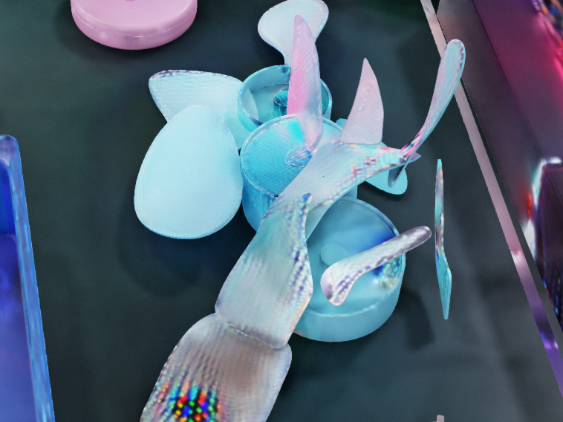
Check which of the surface at [82, 107] and the surface at [345, 312] is farther from the camera.

The surface at [82, 107]

Of the surface at [362, 312] and the surface at [213, 1], is the latter farther from the camera? Write 1 for yes and 0 for no.

1

Would you say the surface at [126, 154] is behind the surface at [119, 359], depth-wise, from the camera's view? Write 1 for yes and 0 for no.

1

Estimate depth: the surface at [165, 216]. Report lengths in millimeters.

535 millimetres

How far is the surface at [119, 359] away from the surface at [82, 107] in millimeters?

167 millimetres

